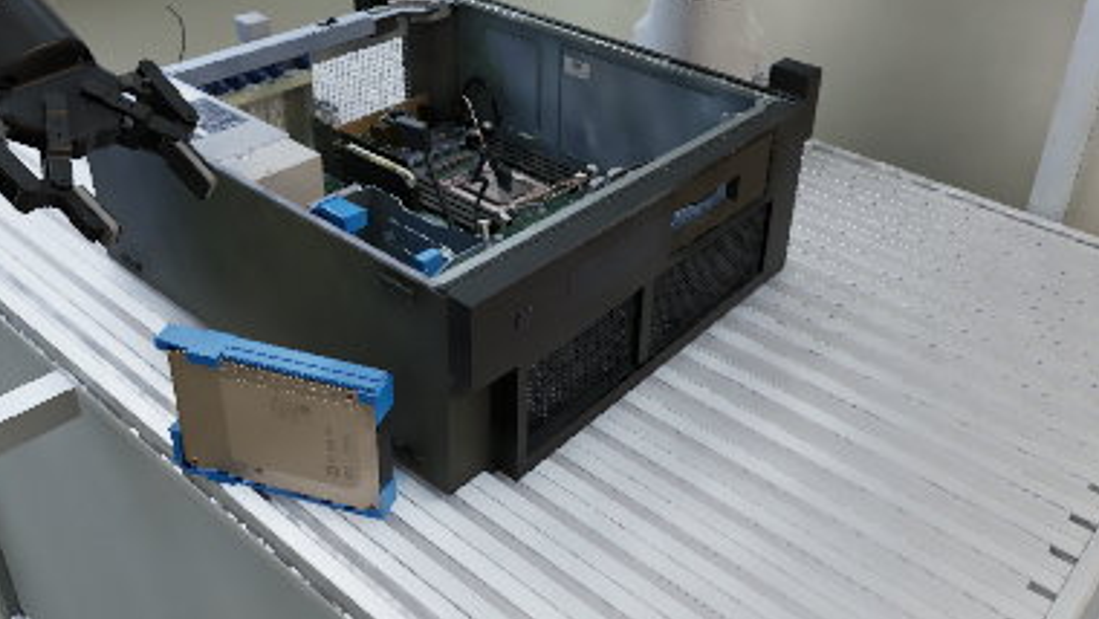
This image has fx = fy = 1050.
need width of the drive caddy @ (x=255, y=441)
Answer in a sentence. The width of the drive caddy @ (x=255, y=441) is about 0.151 m.
